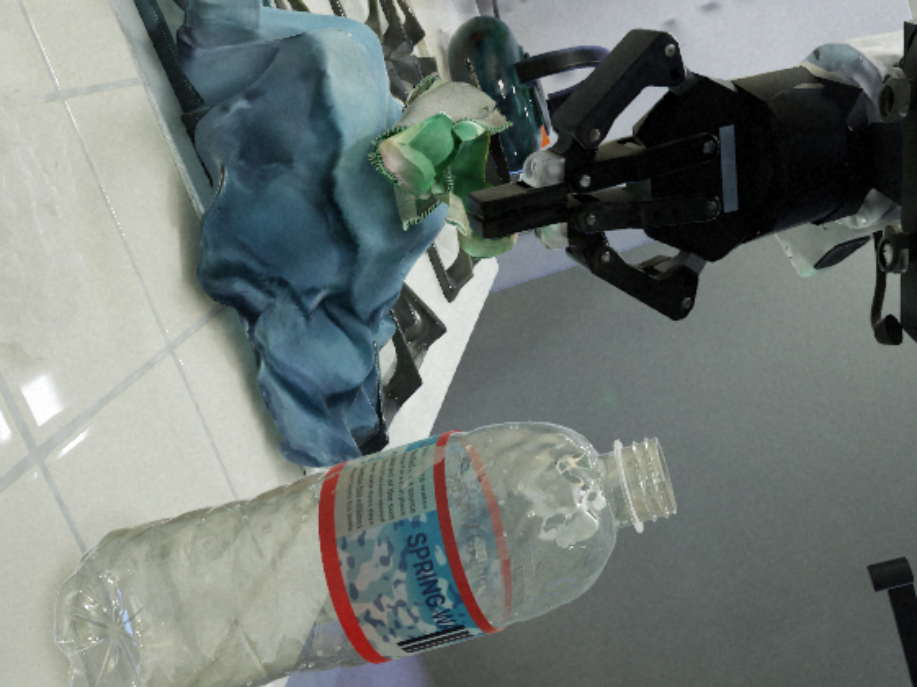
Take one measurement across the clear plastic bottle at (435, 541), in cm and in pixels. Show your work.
True size: about 19.1 cm
Edge pixels: (60, 649), (668, 475)
Size in the image = sqrt((668 - 60)^2 + (649 - 475)^2) = 632 px
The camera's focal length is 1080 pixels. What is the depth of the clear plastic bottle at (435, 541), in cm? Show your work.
Depth = focal length * true size / size in the image = 1080 * 19.1 / 632 = 32.6 cm
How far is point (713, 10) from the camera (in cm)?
194.3
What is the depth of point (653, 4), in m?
1.944
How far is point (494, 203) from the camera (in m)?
0.430
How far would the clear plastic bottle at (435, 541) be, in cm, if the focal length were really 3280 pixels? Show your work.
Depth = focal length * true size / size in the image = 3280 * 19.1 / 632 = 99.1 cm
